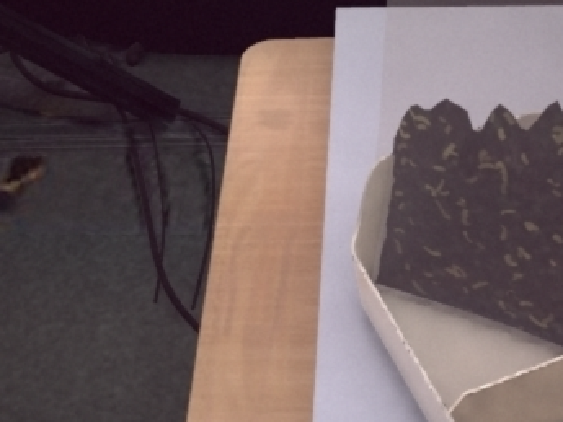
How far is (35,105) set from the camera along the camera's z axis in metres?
1.83

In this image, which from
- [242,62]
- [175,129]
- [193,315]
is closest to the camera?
[242,62]

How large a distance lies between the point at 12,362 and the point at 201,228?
1.080 feet

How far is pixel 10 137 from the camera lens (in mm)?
1740

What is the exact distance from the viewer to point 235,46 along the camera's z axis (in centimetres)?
187.2

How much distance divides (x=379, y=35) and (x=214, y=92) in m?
0.99

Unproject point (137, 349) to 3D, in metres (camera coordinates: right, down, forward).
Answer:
(-0.187, 0.181, 1.428)

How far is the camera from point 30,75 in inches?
73.65

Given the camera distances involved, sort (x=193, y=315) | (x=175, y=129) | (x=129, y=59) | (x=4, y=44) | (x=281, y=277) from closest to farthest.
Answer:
(x=281, y=277), (x=193, y=315), (x=4, y=44), (x=175, y=129), (x=129, y=59)

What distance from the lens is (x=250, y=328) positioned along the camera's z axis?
66.5cm

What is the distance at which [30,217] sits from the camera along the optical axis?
1.63 meters

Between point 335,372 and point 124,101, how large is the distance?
110.7 centimetres

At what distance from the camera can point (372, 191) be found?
0.61 m

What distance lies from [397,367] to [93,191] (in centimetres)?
111.2

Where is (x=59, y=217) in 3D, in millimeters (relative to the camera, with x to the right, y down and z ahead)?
(-329, 10, 1625)

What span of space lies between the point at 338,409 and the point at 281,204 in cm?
18.9

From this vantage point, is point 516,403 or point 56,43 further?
point 56,43

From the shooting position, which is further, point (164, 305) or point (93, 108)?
point (93, 108)

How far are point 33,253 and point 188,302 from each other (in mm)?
256

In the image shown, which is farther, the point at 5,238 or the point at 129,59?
the point at 129,59

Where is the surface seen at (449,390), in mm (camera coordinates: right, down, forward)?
(91, 98, 594)

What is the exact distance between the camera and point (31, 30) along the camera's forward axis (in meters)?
1.60

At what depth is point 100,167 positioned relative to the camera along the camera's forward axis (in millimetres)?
1701
